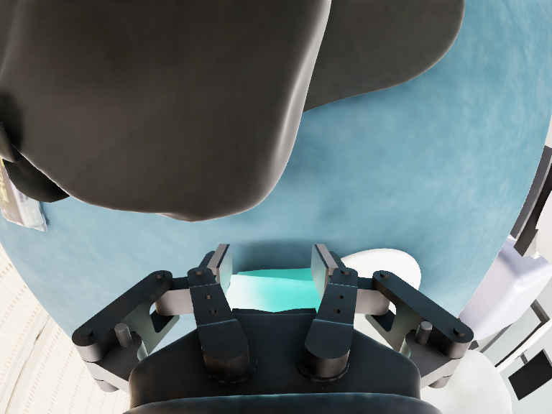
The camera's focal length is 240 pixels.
- What's the camera depth reading for the point at [138, 159]? Round it.
- 4cm.
- Let me know whether the point at [239, 311] is farther from the camera than 20cm.
- No.
- As seen in the photo, which lies farther from the camera: the point at [212, 36] or the point at [452, 364]?
- The point at [452, 364].
- Need depth of the point at [385, 70] from the camera. Round it.
- 11cm.
- Is the point at [233, 326] less than 3cm from the camera?
- No.
- How far is the point at [223, 310] from where the picture was taken? Round it.
- 7cm.
